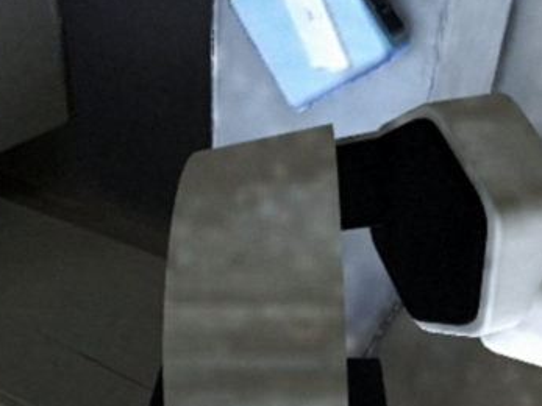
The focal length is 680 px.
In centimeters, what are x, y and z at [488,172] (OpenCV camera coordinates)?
(3.9, -0.5, 11.7)

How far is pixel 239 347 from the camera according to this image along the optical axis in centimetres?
10.2

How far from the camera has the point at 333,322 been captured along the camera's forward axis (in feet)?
0.327

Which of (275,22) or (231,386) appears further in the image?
(275,22)

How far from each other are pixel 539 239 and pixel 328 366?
0.048 metres

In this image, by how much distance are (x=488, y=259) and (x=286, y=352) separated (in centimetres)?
4.2

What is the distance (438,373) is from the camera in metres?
0.615

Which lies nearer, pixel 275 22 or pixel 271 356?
pixel 271 356

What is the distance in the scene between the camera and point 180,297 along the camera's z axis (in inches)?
4.21

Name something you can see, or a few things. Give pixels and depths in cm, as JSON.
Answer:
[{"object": "light blue box", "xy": [306, 38], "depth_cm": 58.5}]

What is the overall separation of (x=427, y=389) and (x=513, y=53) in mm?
334

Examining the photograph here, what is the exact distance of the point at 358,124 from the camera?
0.642m

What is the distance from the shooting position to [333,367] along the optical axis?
9.8 centimetres

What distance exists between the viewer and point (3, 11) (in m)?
1.308

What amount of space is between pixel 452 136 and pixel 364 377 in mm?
46

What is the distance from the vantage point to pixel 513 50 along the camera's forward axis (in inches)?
25.53

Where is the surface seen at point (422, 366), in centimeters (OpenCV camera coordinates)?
(14.4, 15.4, 62.6)
